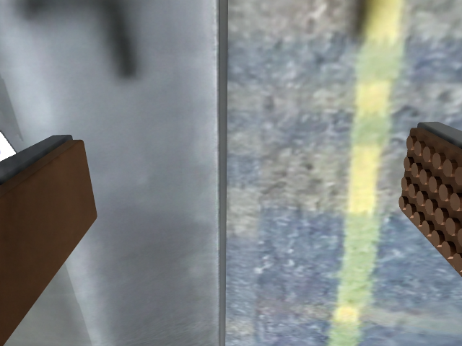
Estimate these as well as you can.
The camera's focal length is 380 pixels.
The spot at pixel [69, 24]: left or right of the hand?
1. right 2. left
Answer: 2
What depth does the camera see the spot at pixel [51, 38] at?
1. 7 centimeters 2. 33 centimeters 3. 12 centimeters 4. 20 centimeters
Answer: 3
What's the left-right, up-down, front-back correction to get the jaws on the spot at pixel [384, 73]?
1. right: 6 centimeters, up: 2 centimeters, forward: 6 centimeters 2. left: 6 centimeters, up: 2 centimeters, forward: 6 centimeters
Answer: 1
